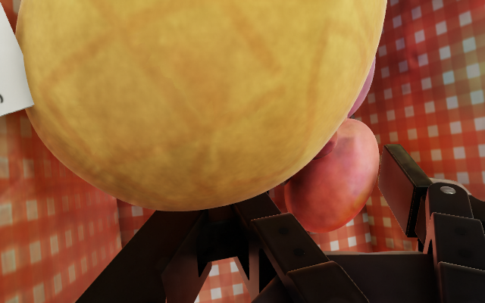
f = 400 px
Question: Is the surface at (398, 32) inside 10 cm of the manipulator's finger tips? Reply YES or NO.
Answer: YES.

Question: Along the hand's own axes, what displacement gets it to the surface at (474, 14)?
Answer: Right 5.4 cm, up 6.2 cm, forward 0.6 cm.

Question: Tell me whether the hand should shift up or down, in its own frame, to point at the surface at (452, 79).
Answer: Up.

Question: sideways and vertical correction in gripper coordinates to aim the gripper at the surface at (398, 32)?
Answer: Right 3.7 cm, up 5.1 cm.

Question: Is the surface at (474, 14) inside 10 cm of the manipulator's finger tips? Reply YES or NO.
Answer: YES.

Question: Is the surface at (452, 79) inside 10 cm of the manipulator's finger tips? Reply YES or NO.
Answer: YES.

